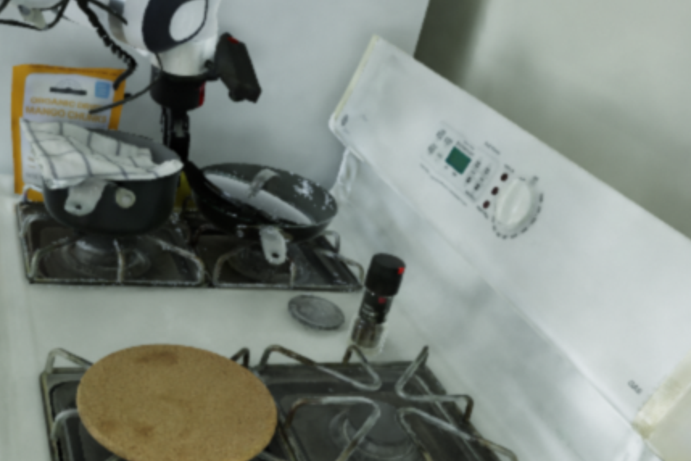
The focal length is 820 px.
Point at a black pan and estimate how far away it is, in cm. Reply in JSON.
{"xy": [155, 200], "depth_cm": 99.4}
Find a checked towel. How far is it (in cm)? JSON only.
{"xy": [70, 142], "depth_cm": 96.5}
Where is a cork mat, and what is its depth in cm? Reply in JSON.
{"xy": [140, 410], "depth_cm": 71.7}
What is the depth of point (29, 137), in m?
0.959
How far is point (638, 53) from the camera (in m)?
1.032
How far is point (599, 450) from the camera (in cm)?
80.7
